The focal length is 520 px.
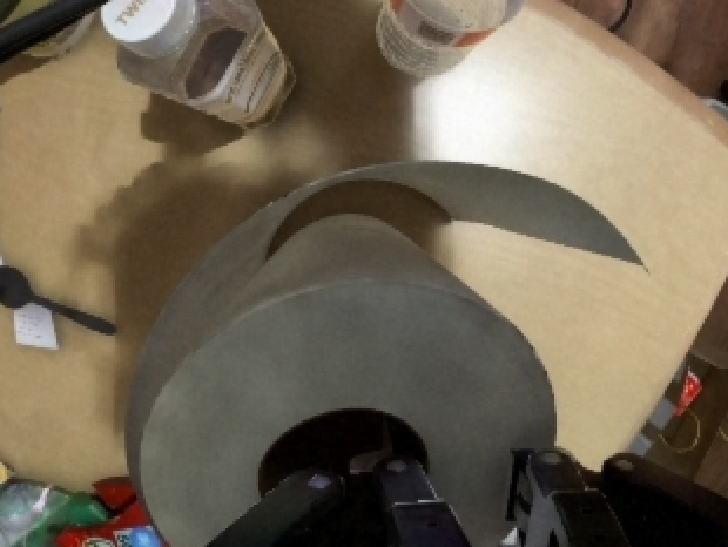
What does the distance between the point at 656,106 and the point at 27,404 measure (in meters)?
0.626

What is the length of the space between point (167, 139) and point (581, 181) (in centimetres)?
32.3

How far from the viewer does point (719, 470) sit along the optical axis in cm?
133.8

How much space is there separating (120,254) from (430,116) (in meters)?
0.265

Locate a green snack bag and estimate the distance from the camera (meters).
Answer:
(17, 543), 0.402 meters

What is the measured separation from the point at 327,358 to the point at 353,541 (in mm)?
44

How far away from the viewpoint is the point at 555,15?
14.36 inches

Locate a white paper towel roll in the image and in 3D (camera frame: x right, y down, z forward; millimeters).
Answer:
(351,353), at (-3, 19, 122)

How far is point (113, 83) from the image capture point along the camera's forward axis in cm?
36.5

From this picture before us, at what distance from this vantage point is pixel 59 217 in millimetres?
384

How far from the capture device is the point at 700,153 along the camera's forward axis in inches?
15.26

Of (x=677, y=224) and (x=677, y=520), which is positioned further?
(x=677, y=224)

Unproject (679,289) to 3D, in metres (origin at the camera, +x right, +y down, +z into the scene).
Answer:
(0.284, 0.004, 0.413)

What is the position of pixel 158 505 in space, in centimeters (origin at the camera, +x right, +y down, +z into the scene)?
(-5.9, 6.4, 12.8)

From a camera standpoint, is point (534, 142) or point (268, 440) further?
point (534, 142)

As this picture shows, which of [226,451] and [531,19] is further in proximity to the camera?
[531,19]

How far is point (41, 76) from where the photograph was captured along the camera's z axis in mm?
359

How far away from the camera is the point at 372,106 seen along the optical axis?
0.378 metres

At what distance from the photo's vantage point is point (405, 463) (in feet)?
0.384
